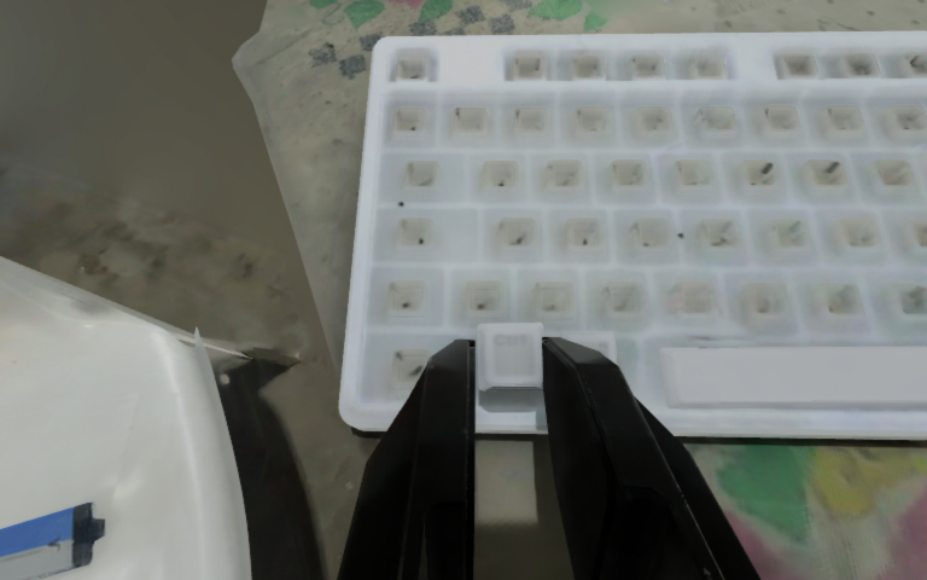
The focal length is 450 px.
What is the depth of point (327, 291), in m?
0.141
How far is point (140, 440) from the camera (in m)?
0.436
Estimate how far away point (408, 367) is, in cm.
12.3
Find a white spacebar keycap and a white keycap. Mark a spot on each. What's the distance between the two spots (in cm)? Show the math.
White spacebar keycap: at (907, 371), depth ≈ 11.5 cm
White keycap: at (512, 363), depth ≈ 10.2 cm
Gap across the image ≈ 10.3 cm
Depth gap = 11.5 − 10.2 = 1.3 cm
Total distance = √(gap across the image² + depth gap²) = √(10.3² + 1.3²) = 10.4 cm
